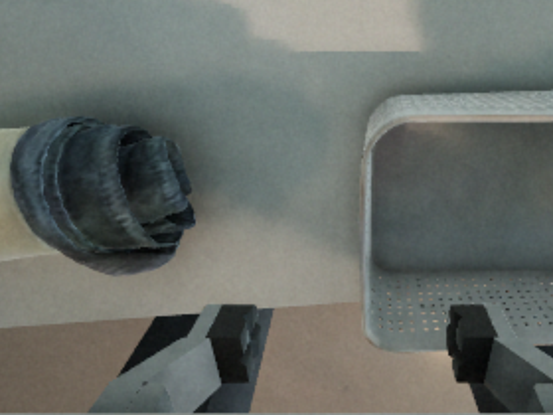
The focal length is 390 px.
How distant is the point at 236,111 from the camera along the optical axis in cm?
18.6

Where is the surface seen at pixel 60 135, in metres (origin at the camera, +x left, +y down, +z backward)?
(0.069, -0.022, -0.164)

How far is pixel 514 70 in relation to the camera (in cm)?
15.5

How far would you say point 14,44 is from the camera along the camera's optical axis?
193 mm

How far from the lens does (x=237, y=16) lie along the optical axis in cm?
17.1

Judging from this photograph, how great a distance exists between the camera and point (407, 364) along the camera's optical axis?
1181 mm

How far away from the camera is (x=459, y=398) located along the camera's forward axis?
1208 millimetres

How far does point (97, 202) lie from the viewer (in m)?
0.156

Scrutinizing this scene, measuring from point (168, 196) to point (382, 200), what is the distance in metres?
0.095

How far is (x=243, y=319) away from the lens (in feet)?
0.374

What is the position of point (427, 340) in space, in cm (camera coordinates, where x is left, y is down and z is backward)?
(-6.9, 5.9, -15.1)

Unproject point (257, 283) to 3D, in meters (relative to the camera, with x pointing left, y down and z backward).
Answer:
(0.003, 0.045, -0.221)

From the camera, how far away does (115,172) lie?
6.16 inches
